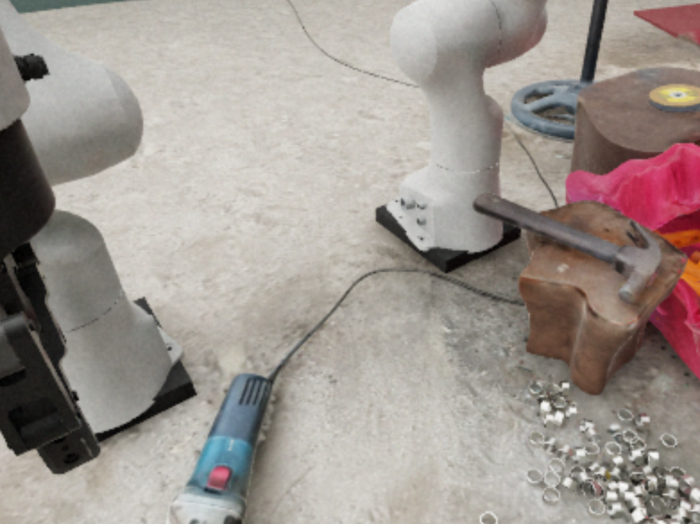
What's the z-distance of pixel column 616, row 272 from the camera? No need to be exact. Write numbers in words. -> Sixty-three centimetres.
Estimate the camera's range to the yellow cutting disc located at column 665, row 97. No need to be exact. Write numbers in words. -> One hundred three centimetres.
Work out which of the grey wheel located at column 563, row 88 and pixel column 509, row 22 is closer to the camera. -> Pixel column 509, row 22.
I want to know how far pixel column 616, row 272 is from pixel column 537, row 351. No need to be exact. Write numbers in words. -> Sixteen centimetres.
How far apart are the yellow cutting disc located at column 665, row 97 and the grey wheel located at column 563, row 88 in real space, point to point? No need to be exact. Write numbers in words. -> Forty-six centimetres.
